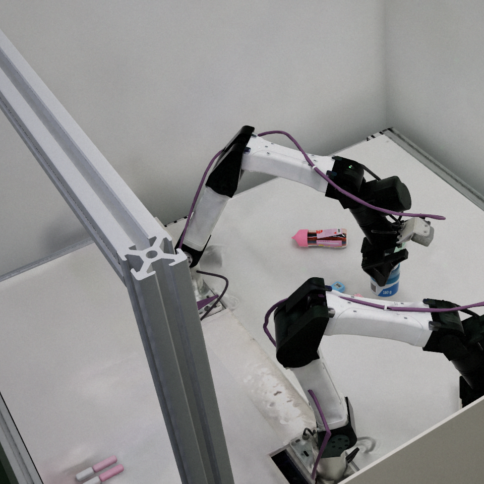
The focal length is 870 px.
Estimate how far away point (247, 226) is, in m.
2.270
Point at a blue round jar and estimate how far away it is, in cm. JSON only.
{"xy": [384, 292], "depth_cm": 190.9}
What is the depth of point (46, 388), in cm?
189.6
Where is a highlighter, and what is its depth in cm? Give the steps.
Pixel: (82, 476)
Endpoints: (76, 478), (116, 457)
Span in the image = √((116 - 76)² + (478 - 457)²) = 45 px
Real span ≈ 8.4 cm
Distance from the camera = focal length · real span / span in the image = 870 · 8.4 / 45 = 162.4 cm
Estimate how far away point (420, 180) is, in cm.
237.2
